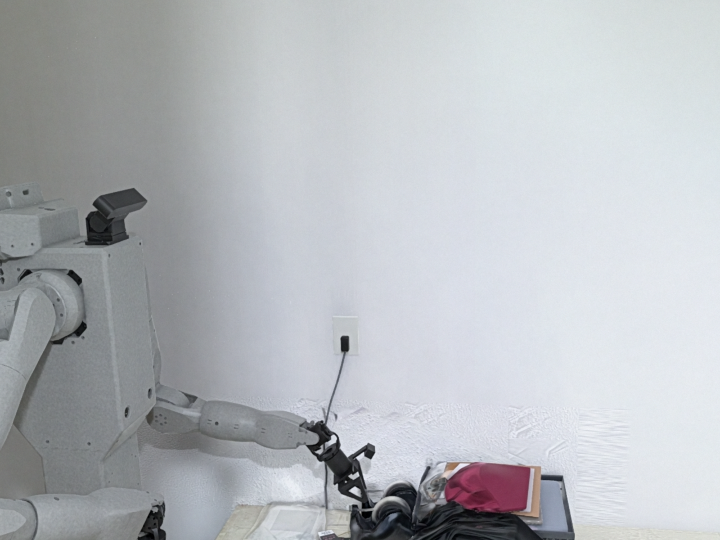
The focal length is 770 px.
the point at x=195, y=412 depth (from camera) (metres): 2.1
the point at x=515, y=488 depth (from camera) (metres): 2.0
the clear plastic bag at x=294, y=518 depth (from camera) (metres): 2.3
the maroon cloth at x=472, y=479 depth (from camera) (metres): 2.0
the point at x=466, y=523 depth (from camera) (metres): 1.9
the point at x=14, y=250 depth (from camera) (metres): 1.7
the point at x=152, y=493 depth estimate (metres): 1.7
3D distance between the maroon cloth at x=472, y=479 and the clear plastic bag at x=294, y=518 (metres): 0.6
